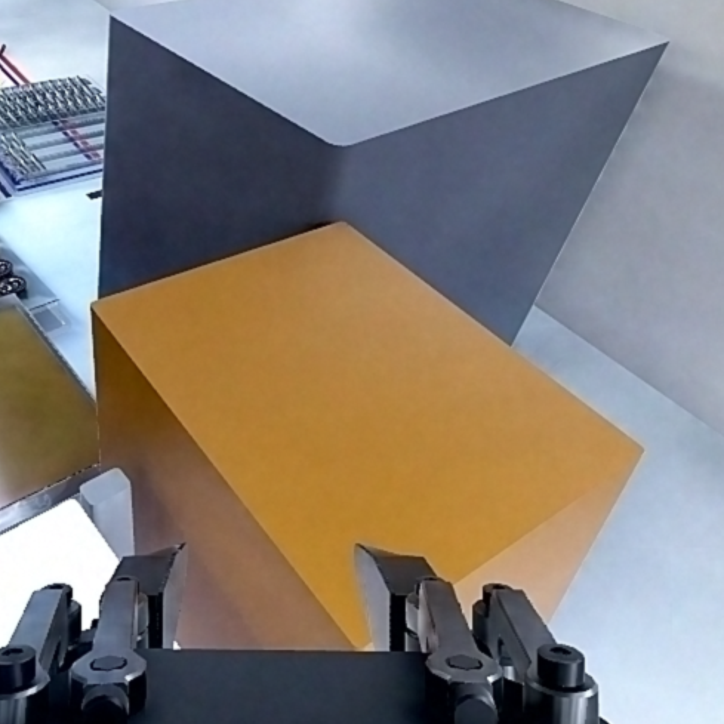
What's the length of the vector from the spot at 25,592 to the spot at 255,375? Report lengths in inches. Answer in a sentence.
The spot at 255,375 lies at a distance from the spot at 25,592 of about 5.5 inches.

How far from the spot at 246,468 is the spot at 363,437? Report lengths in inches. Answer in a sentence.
In the real scene, the spot at 363,437 and the spot at 246,468 are separated by 2.2 inches, point to point.

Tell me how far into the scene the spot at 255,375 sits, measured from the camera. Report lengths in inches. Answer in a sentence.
In this image, the depth of the spot at 255,375 is roughly 14.3 inches.

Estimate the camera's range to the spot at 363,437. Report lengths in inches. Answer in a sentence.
The spot at 363,437 appears at a camera distance of 13.6 inches.

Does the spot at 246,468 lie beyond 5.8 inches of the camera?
Yes

